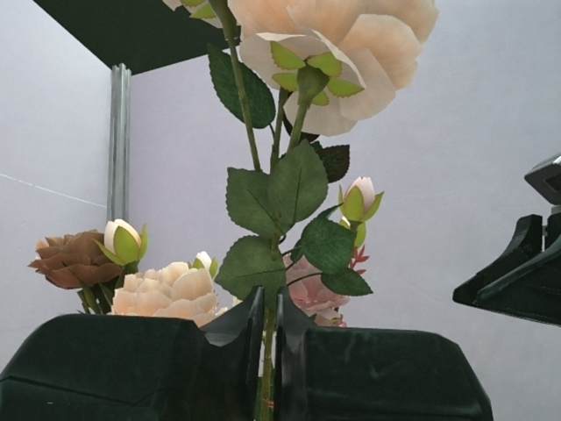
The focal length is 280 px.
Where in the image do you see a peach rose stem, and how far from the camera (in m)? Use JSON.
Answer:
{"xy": [335, 84], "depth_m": 0.109}

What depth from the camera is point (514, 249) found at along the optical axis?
25.9cm

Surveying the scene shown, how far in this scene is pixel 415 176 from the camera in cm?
50.6

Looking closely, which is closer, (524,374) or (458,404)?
(458,404)

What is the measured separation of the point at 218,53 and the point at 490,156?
21.14 inches

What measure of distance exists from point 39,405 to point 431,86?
2.147 feet

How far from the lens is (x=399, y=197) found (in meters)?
0.504

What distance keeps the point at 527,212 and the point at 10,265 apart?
802 millimetres

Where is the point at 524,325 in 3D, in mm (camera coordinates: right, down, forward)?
(371, 175, 423)

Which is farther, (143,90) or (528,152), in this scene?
(143,90)

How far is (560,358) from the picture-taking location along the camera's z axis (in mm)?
406

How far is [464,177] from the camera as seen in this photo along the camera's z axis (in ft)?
1.603

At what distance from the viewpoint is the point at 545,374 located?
40.5 centimetres

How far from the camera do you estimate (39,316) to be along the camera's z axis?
430 millimetres

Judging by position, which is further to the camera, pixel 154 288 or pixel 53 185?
pixel 53 185

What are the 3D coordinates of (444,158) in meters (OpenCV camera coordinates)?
(0.297, -0.094, 0.503)

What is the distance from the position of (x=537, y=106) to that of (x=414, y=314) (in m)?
0.425

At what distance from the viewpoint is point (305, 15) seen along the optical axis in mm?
87
